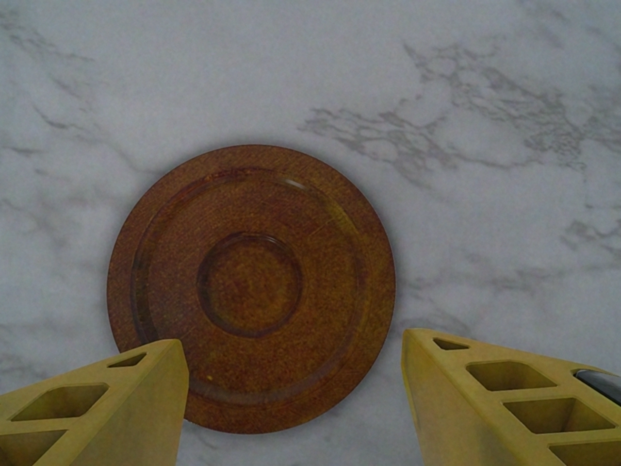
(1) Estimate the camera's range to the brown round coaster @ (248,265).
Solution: 157 mm
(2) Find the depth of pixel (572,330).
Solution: 163 mm
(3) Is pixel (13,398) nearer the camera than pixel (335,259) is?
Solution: Yes
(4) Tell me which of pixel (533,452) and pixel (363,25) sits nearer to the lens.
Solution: Pixel (533,452)
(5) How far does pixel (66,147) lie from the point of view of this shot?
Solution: 167 mm
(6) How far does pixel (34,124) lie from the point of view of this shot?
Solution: 168 mm
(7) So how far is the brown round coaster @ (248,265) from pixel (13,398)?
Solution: 95 mm
